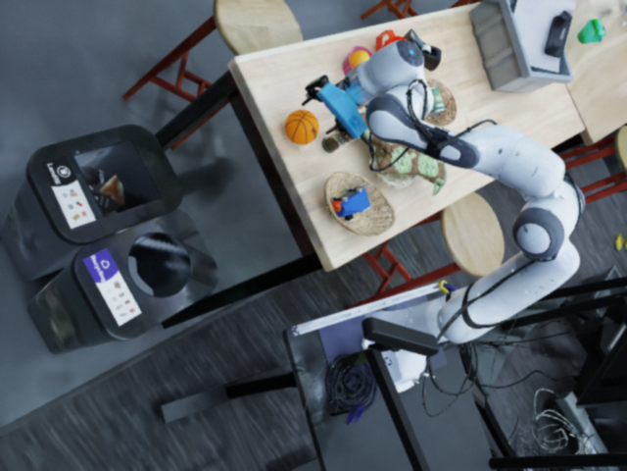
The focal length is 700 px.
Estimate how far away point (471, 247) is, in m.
2.660
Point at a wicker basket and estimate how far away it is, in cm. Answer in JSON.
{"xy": [359, 219], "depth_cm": 187.8}
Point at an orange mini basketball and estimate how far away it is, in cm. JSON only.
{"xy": [297, 130], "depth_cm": 175.2}
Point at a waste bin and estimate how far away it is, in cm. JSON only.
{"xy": [129, 283], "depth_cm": 192.7}
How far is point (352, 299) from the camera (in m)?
3.151
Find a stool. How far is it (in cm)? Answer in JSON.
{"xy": [236, 30], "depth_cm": 224.6}
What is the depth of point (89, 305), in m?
1.858
